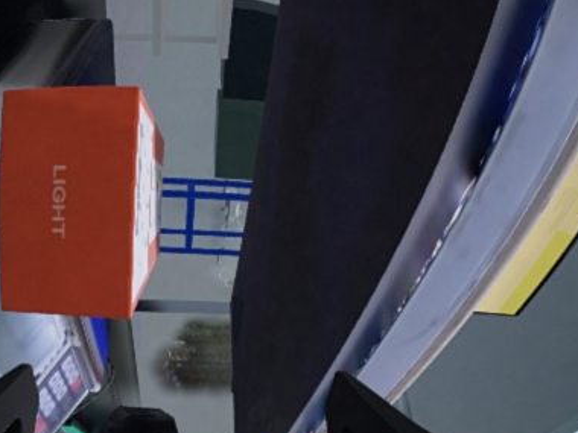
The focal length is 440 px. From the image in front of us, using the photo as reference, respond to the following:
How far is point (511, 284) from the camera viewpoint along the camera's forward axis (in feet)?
2.140

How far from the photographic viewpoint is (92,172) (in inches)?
6.05

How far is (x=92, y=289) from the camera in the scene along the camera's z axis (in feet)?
0.512

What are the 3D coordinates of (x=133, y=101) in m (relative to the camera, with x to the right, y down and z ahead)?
(-0.057, -0.046, 0.156)

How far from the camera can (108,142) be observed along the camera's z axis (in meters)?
0.155

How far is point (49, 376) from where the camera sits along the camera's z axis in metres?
0.293

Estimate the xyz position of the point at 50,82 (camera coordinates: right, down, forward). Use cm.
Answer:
(-14.6, -9.2, 24.3)

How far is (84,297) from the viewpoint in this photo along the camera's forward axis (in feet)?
0.510

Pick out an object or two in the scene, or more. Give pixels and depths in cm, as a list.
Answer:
- orange box (98, 213): 15.5 cm

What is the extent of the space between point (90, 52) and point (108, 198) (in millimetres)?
196

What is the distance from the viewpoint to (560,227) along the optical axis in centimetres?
57.6

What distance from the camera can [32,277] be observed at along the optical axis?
150mm
